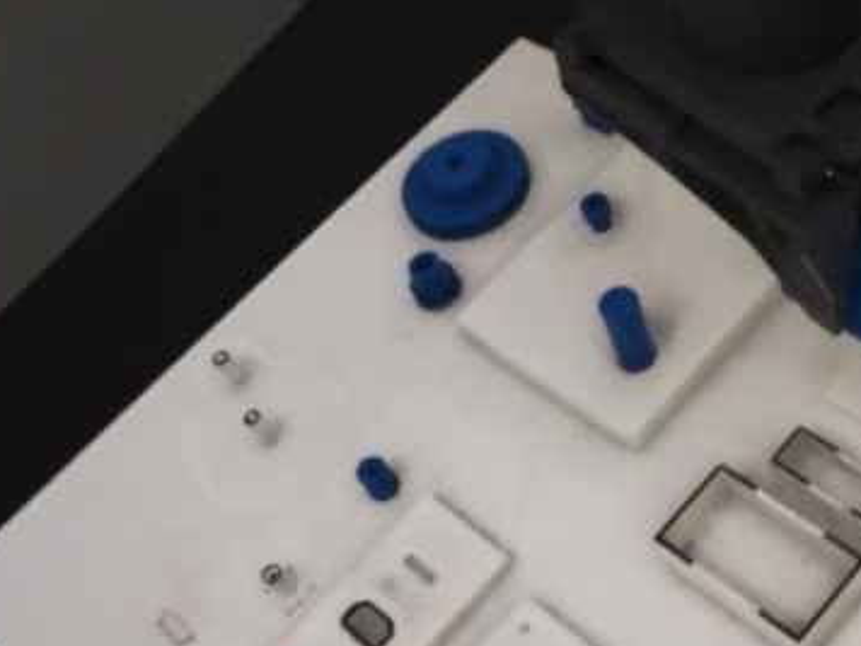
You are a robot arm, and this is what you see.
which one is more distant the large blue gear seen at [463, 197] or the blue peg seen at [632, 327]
The large blue gear.
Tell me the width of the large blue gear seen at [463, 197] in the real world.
Approximately 0.061 m.
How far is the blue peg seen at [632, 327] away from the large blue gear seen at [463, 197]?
Approximately 0.140 m.
